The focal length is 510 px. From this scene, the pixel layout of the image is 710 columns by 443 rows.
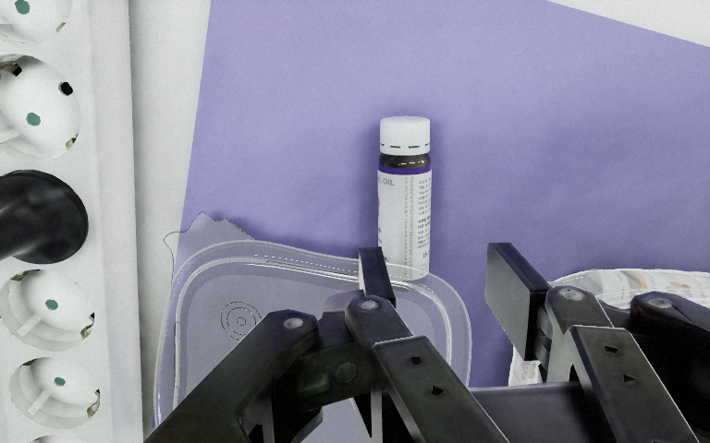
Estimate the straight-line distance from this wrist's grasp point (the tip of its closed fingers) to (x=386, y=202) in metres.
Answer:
0.058

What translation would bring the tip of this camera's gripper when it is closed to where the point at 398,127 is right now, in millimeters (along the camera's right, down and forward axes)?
(-8, -55, 39)

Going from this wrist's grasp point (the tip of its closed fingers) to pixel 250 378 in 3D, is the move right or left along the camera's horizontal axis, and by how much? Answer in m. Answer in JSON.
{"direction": "left", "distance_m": 0.046}

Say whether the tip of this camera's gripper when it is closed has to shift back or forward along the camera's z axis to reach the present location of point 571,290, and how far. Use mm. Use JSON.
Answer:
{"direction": "back", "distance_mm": 44}

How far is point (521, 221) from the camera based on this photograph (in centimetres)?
25.2

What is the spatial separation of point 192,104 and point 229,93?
18 mm

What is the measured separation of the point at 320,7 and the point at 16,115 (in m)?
0.130

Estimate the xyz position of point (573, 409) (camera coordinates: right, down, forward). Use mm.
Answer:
(39, 34, 91)

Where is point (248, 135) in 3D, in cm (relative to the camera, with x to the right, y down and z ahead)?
(-4.9, -3.9, 23.1)

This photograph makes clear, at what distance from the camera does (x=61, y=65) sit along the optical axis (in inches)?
7.11

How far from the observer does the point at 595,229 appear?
10.05 inches

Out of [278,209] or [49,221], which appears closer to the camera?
[49,221]

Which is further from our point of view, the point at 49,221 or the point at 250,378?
the point at 49,221

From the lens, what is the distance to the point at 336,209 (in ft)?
0.803

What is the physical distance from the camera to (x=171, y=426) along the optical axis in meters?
0.085

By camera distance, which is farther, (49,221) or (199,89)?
(199,89)

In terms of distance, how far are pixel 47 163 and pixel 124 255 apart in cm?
5.4

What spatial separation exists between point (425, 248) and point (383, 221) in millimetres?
23

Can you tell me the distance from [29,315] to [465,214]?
207 millimetres

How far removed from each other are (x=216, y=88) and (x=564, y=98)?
15.7 cm

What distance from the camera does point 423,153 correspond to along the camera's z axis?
21.6 centimetres

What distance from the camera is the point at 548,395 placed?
95 mm

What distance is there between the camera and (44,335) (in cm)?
22.6

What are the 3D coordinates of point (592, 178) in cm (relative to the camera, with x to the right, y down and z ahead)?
(11.5, -2.1, 24.6)

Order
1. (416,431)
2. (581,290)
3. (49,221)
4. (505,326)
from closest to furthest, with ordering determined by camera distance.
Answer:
(416,431) → (581,290) → (505,326) → (49,221)

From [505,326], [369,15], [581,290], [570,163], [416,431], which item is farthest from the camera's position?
[570,163]

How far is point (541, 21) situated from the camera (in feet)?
0.726
